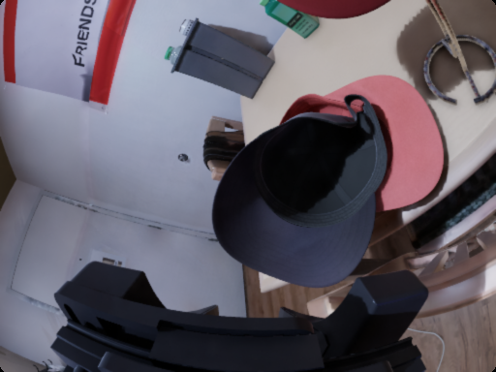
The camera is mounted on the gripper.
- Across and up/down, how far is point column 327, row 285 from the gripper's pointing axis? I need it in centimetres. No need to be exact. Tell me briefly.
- Shift 8 centimetres right and 3 centimetres down.
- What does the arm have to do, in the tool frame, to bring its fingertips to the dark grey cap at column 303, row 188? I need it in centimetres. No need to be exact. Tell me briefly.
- You'd move 8 centimetres right, 4 centimetres up and 19 centimetres forward.
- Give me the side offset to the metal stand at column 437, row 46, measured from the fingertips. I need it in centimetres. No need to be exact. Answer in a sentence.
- The TCP must translate sideways to align with the metal stand at column 437, row 46, by 29 centimetres right.
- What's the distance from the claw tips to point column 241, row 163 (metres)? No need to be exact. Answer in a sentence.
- The Euclidean distance from the gripper fingertips to point column 241, row 163 is 0.15 metres.
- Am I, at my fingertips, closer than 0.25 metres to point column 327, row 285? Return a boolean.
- true
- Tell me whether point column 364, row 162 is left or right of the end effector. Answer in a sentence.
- For alignment with point column 364, row 162, the direction of travel is right.
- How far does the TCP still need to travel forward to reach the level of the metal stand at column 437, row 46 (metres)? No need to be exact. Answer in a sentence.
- The fingertips would draw level with the metal stand at column 437, row 46 after a forward move of 0.14 metres.
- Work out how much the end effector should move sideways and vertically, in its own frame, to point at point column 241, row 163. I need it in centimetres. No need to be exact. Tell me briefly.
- You'd move 1 centimetre left and 9 centimetres up.
